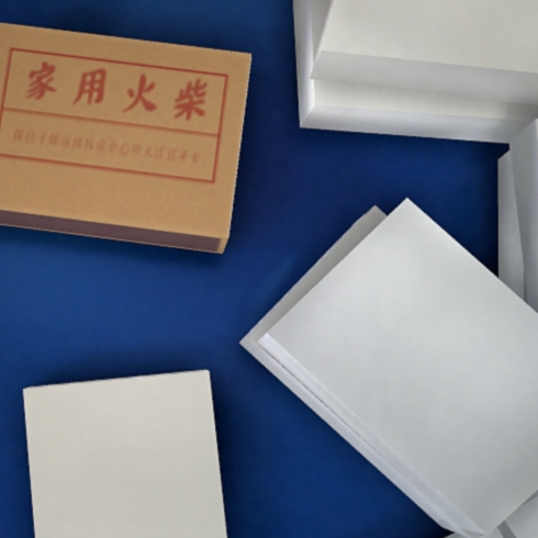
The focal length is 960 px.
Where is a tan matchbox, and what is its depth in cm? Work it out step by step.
Pixel: (55, 127)
Endpoints: (93, 237), (119, 37)
Size in the image = sqrt((119 - 93)**2 + (237 - 37)**2) = 202 px
True size ~ 3.8 cm
Depth = focal length * true size / size in the image = 960 * 3.8 / 202 = 18.1 cm
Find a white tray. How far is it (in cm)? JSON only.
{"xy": [385, 468], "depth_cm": 17.7}
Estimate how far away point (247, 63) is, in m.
0.180
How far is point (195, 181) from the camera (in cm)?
17.7
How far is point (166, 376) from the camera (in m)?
0.175
